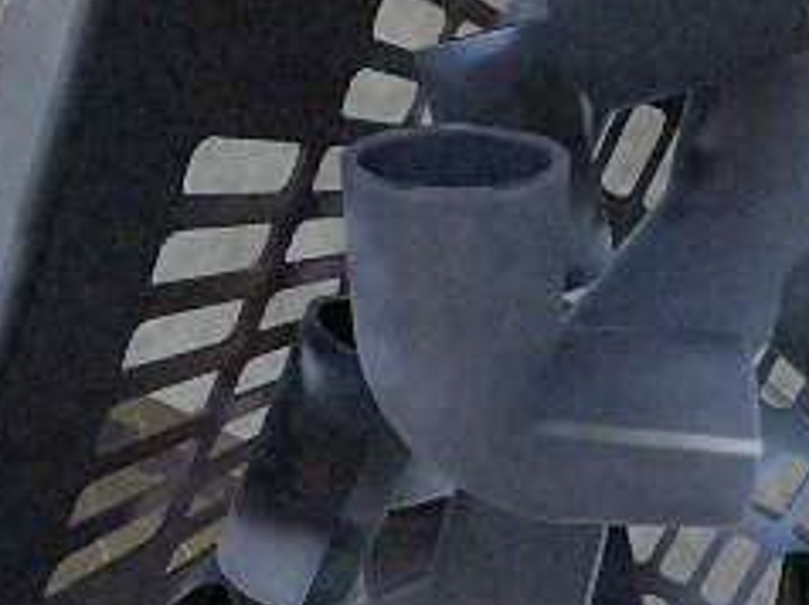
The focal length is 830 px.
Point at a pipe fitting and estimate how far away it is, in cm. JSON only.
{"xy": [334, 501], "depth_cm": 21.5}
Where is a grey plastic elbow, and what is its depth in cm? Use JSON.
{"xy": [440, 317], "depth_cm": 16.1}
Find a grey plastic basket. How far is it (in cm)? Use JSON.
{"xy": [69, 185], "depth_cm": 12.6}
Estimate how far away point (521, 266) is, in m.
0.161
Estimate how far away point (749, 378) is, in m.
0.180
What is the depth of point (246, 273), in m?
0.184
